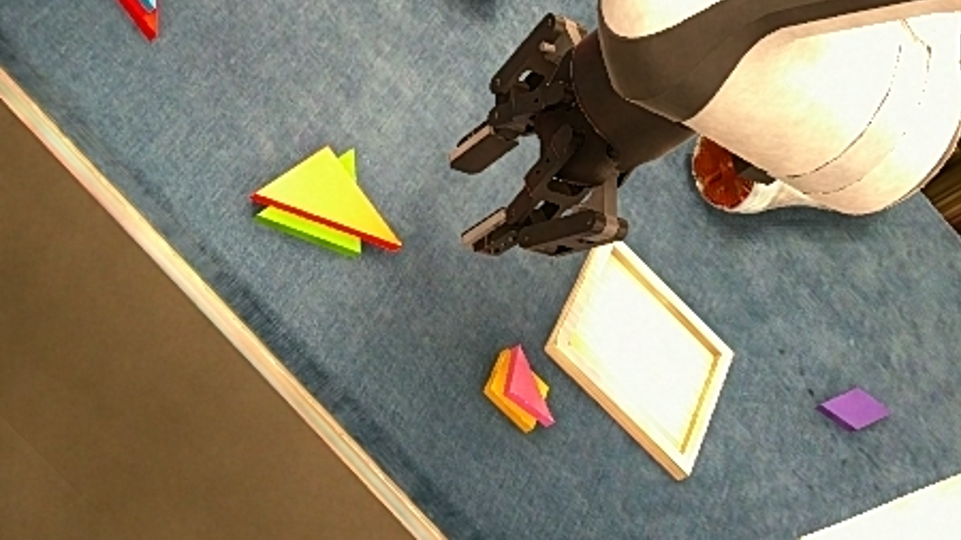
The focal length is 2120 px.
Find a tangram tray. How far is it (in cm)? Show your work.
Position in the image: (673, 363)
Edges: (574, 287), (708, 418)
Size in pixels = √((708 - 574)² + (418 - 287)²) = 187 px
Actual size ≈ 11.9 cm
Depth = focal length × actual size / size in pixels = 2120 × 11.9 / 187 = 134.9 cm
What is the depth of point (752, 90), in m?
0.895
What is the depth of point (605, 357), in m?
1.265
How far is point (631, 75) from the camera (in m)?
0.903
